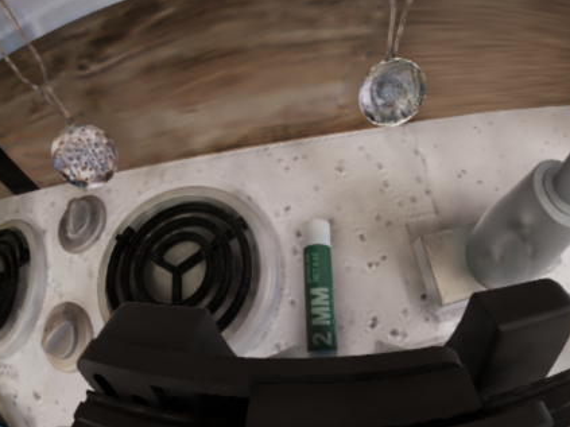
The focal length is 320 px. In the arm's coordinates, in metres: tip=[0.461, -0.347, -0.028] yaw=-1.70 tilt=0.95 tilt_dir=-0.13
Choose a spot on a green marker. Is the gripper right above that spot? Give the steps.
Green marker: pixel (317, 306)
Going straight down, the gripper lands at: (337, 350)
Error right in the picture ≈ -0.009 m
Error up in the picture ≈ 0.024 m
Picture right, in the arm's axes = (cos(yaw), sin(yaw)) = (cos(-1.70), sin(-1.70)) = (-0.129, -0.992)
Picture up, in the arm's axes = (-sin(yaw), cos(yaw)) = (0.992, -0.129)
Move = error right × picture right + error up × picture up = -0.009 × (-0.129, -0.992) + 0.024 × (0.992, -0.129) = (0.025, 0.006) m
Target = tip + move = (0.461, -0.347) + (0.025, 0.006) = (0.486, -0.341) m
Length of the move = √(0.025² + 0.006²) = 0.026 m
Lined up (within 0.02 m)? 0.026 ≥ 0.02, so no
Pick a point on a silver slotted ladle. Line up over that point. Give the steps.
Silver slotted ladle: pixel (85, 174)
Going straight down, the gripper lands at: (337, 350)
Error right in the picture ≈ -0.160 m
Error up in the picture ≈ 0.095 m
Picture right, in the arm's axes = (cos(yaw), sin(yaw)) = (cos(-1.70), sin(-1.70)) = (-0.129, -0.992)
Picture up, in the arm's axes = (-sin(yaw), cos(yaw)) = (0.992, -0.129)
Move = error right × picture right + error up × picture up = -0.160 × (-0.129, -0.992) + 0.095 × (0.992, -0.129) = (0.115, 0.146) m
Target = tip + move = (0.461, -0.347) + (0.115, 0.146) = (0.576, -0.201) m
Length of the move = √(0.115² + 0.146²) = 0.186 m
Already lined up (within 0.02 m)? 0.186 ≥ 0.02, so no
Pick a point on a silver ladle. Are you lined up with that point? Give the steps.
Silver ladle: pixel (390, 86)
Going straight down, the gripper lands at: (337, 350)
Error right in the picture ≈ 0.038 m
Error up in the picture ≈ 0.127 m
Picture right, in the arm's axes = (cos(yaw), sin(yaw)) = (cos(-1.70), sin(-1.70)) = (-0.129, -0.992)
Picture up, in the arm's axes = (-sin(yaw), cos(yaw)) = (0.992, -0.129)
Move = error right × picture right + error up × picture up = 0.038 × (-0.129, -0.992) + 0.127 × (0.992, -0.129) = (0.121, -0.054) m
Target = tip + move = (0.461, -0.347) + (0.121, -0.054) = (0.582, -0.401) m
Length of the move = √(0.121² + (-0.054)²) = 0.133 m
Lined up (within 0.02 m)? 0.133 ≥ 0.02, so no
